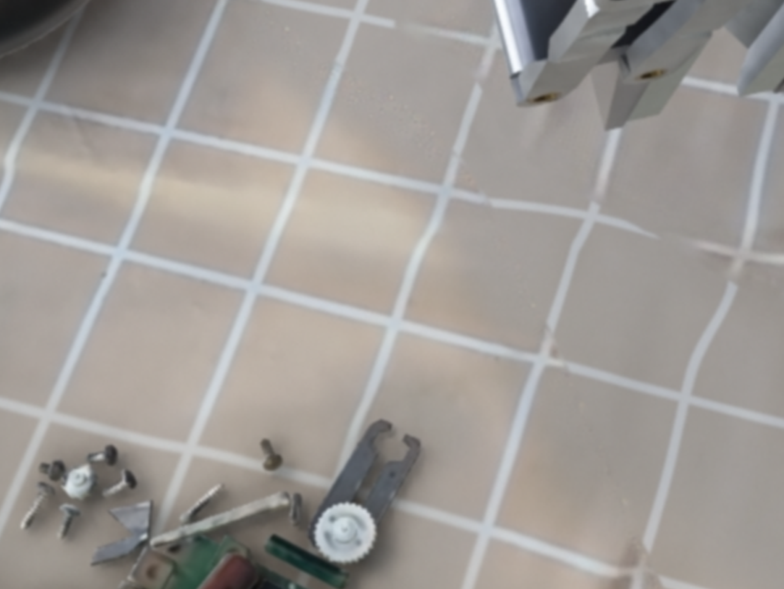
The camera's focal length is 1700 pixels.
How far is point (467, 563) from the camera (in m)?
0.444
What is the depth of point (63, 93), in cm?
52.3
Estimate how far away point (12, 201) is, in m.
0.505
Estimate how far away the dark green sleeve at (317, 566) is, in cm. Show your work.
Physical span ≈ 2.5 cm
Endpoints: (265, 540), (349, 583)
Apparent span = √((349 - 265)² + (583 - 540)²) = 94 px
Distance from the camera = focal length × physical span / apparent span = 1700 × 2.5 / 94 = 45.2 cm
